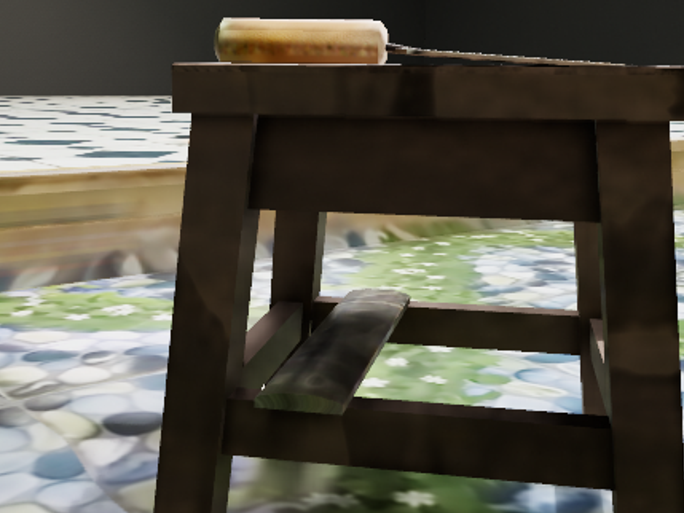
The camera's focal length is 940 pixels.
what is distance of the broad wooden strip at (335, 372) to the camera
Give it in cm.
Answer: 49.8
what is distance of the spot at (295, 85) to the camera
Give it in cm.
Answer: 44.1
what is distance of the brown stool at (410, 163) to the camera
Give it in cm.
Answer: 45.1
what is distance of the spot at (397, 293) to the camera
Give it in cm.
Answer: 68.3
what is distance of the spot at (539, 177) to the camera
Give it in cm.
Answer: 44.0
